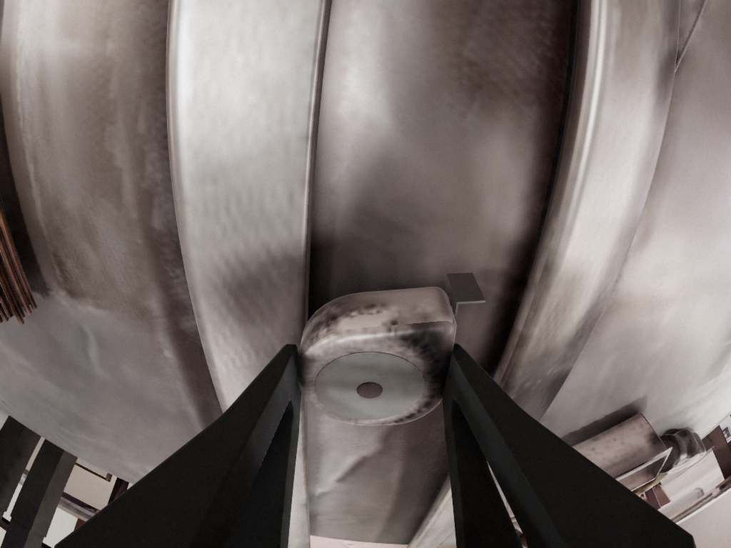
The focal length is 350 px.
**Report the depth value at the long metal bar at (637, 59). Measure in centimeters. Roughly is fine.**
I'd estimate 5 centimeters.

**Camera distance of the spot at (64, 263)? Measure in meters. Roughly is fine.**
It's 0.10 meters away.

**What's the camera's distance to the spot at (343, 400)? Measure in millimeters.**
The spot at (343, 400) sits about 93 millimeters away.

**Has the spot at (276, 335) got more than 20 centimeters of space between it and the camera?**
No.

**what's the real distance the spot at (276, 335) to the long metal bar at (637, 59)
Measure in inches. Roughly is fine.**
5 inches or so.

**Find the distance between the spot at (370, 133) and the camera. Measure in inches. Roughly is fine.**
3 inches from the camera.

